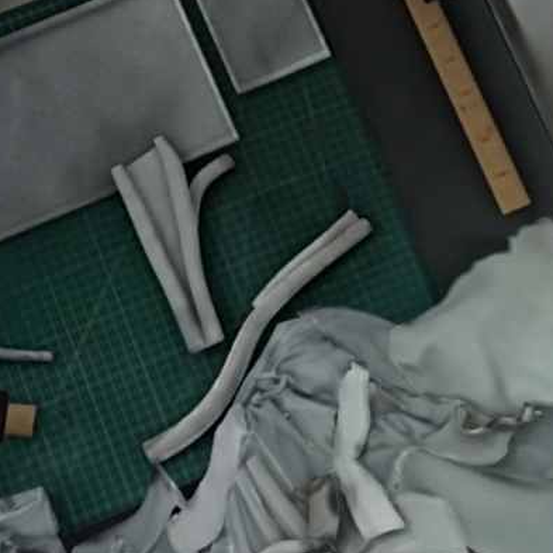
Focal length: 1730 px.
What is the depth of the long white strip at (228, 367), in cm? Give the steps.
Physical size ≈ 27.5 cm
Edges: (150, 462), (355, 213)
Apparent size = √((355 - 150)² + (462 - 213)²) = 323 px
Distance = focal length × physical size / apparent size = 1730 × 27.5 / 323 = 147.3 cm
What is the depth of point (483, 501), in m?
1.423
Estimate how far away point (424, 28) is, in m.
1.546
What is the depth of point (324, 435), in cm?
142.7
